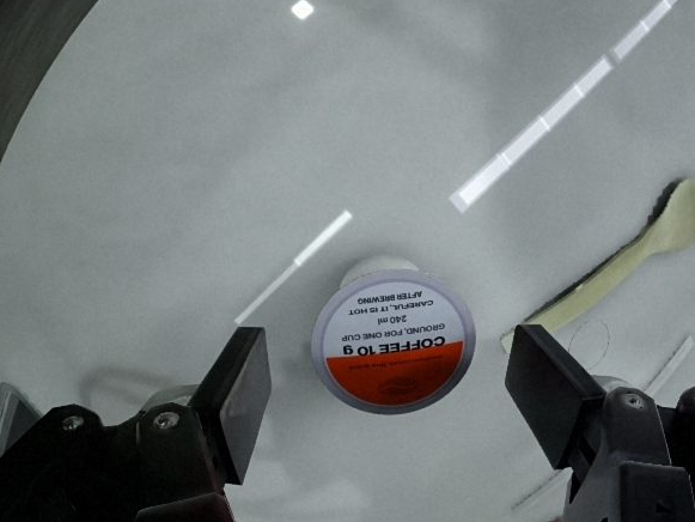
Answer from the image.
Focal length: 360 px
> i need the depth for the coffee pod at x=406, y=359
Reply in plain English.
In camera coordinates, the coffee pod at x=406, y=359 has a depth of 4.0 in.
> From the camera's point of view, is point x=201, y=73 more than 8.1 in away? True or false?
false
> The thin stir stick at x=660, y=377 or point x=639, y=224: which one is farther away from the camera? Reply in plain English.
For the thin stir stick at x=660, y=377 versus point x=639, y=224, the deeper object is the thin stir stick at x=660, y=377.
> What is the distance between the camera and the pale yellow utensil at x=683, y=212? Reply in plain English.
The pale yellow utensil at x=683, y=212 lies at roughly 5.2 in from the camera.
